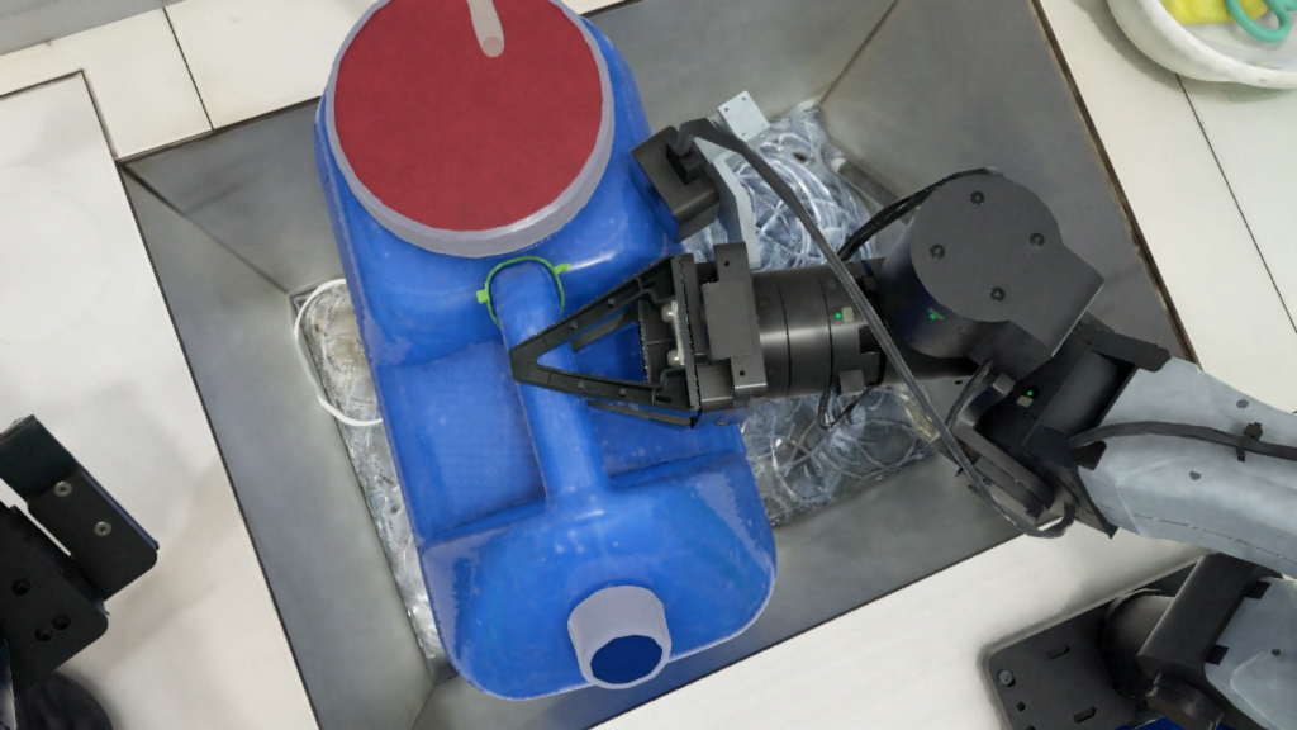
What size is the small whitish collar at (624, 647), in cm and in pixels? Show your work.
Actual size ≈ 4.6 cm
Endpoints: (606, 588), (636, 685)
Size in the image = √((636 - 606)² + (685 - 588)²) = 102 px
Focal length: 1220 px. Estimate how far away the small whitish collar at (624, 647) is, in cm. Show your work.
Distance = focal length · actual size / size in the image = 1220 · 4.6 / 102 = 55.0 cm
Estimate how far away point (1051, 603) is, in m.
0.761
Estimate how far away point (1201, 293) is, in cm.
80.4
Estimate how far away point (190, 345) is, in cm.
74.2
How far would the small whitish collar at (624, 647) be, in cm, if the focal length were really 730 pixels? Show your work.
Distance = focal length · actual size / size in the image = 730 · 4.6 / 102 = 32.9 cm
